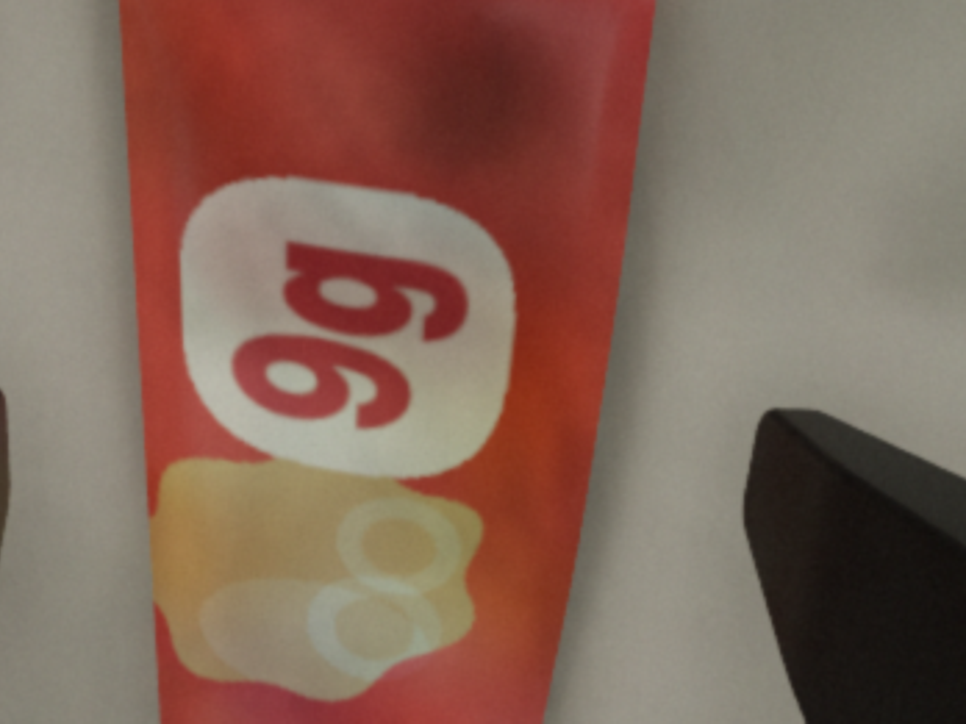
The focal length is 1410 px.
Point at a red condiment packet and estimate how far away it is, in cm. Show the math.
Position in the image: (348, 464)
Edges: (136, 296), (607, 356)
Size in pixels = sqrt((607 - 136)**2 + (356 - 296)**2) = 475 px
Actual size ~ 4.2 cm
Distance from the camera = focal length * actual size / size in pixels = 1410 * 4.2 / 475 = 12.5 cm
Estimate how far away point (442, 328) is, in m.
0.120
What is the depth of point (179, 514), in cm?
13.0
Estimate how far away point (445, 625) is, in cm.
13.0
